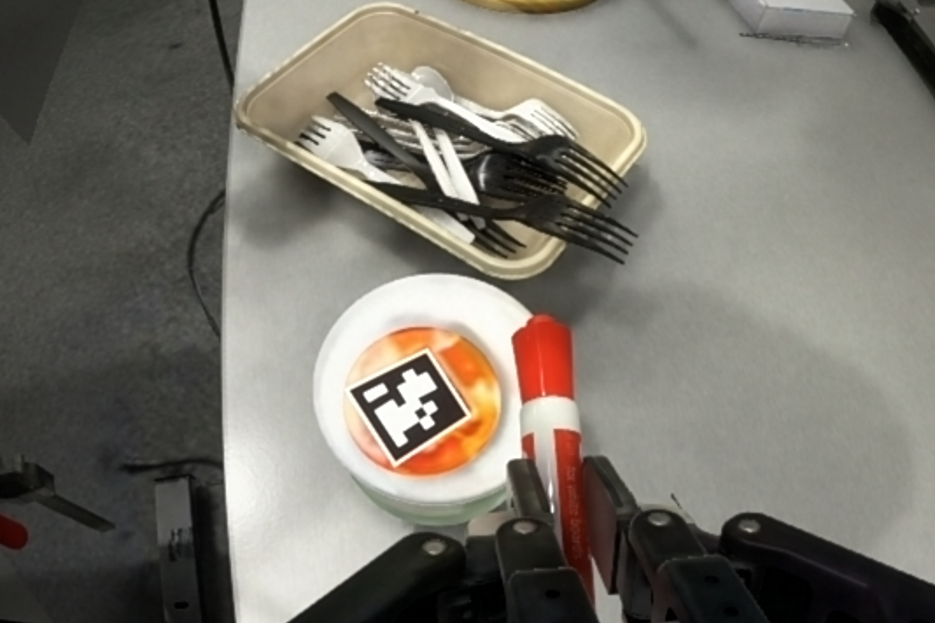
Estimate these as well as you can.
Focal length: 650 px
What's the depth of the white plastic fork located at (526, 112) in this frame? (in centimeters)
36.4 centimeters
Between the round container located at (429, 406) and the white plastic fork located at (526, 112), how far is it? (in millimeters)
218 millimeters
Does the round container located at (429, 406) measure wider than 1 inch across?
yes
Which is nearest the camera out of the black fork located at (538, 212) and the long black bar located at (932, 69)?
the black fork
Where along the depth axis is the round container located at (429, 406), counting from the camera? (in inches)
9.9 inches
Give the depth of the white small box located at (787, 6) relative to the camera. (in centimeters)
44.0 centimeters
